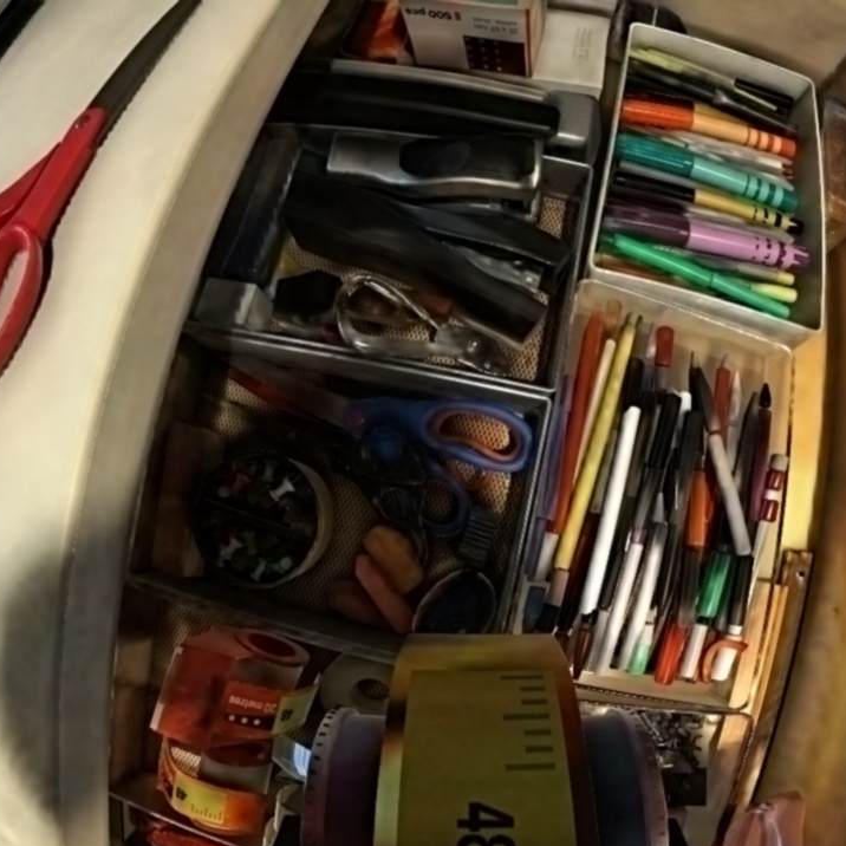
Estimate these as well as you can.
[request] Along the line the hand is pointing, how far ahead of the fingertips does the pen at [684, 599] lie? Roughly is fine.
[reply] 8 inches
[request] For the next grasp on the pen at [684, 599], shift left or shift right?
[reply] right
[request] How far must the end effector travel sideways and vertically to aim directly at the black stapler at [506, 266]? Roughly is fine.
[reply] right 0 inches, up 5 inches
